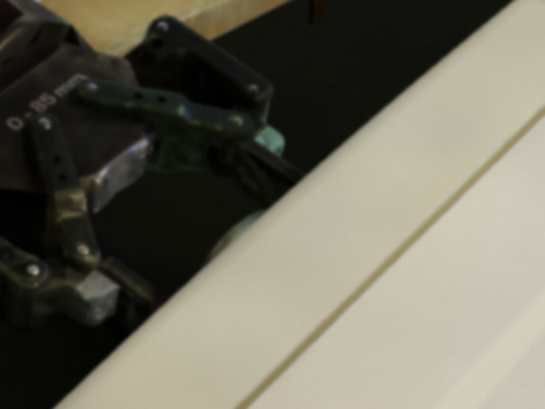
Taking the point at (316, 406) as the reference, the point at (207, 120) is farther away by 0.172 m.
From the point at (316, 406) to the point at (256, 52) it is 1.791 m.
Judging by eye, the point at (198, 351) is 0.471 m from the camera.
Between the point at (321, 115) and the point at (392, 379), the distance is 1.680 m.
Between the point at (392, 379) and the point at (321, 115), the lens is nearest to the point at (392, 379).
Of the two, the point at (256, 52) and the point at (210, 106), the one nearest the camera is the point at (210, 106).
